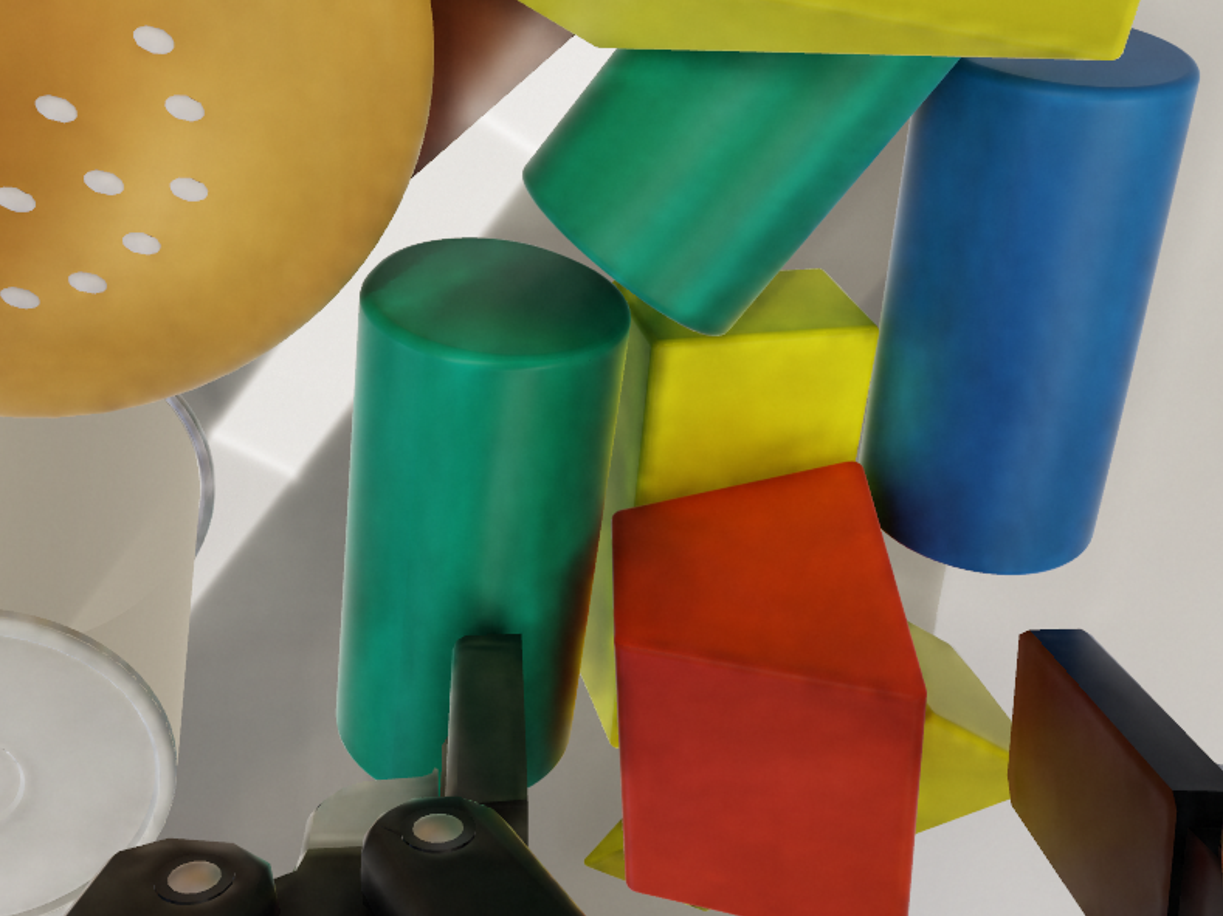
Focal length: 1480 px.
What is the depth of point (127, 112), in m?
0.125
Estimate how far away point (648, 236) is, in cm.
14.9
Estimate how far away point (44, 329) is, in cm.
13.4
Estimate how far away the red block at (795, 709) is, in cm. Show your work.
Physical size ≈ 3.3 cm
Edge pixels: (617, 718), (926, 703)
Size in the image = √((926 − 617)² + (718 − 703)²) = 309 px
Distance from the camera = focal length × physical size / size in the image = 1480 × 3.3 / 309 = 15.8 cm
